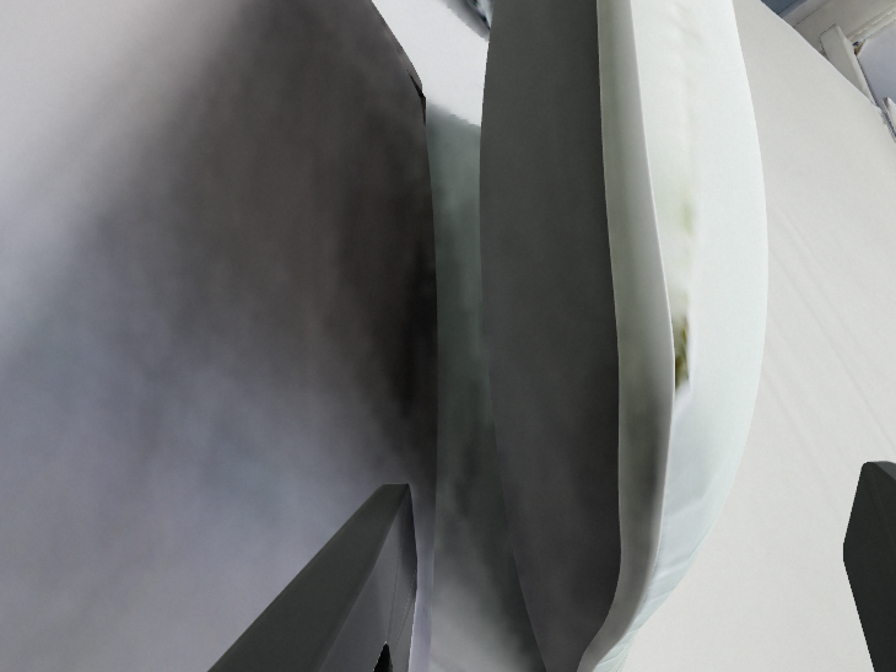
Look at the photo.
Where does the cushion at (572,82) sit laterally compared with the fingertips?
-> Left 0.2 inches.
Gripper needs to go left or right to reach pixel (167,376)?
(A) left
(B) right
-> A
Q: lateral offset of pixel (273,360) from the end effector's fingertips.
(A) left 3.2 inches
(B) right 3.2 inches
-> A
What's the along-axis gap between the gripper tips and the cushion at (572,82)?
(A) 1.0 inches
(B) 1.5 inches
-> B
In this wrist-cam shot, is pixel (737,300) right of the fingers?
(A) Yes
(B) No
-> A
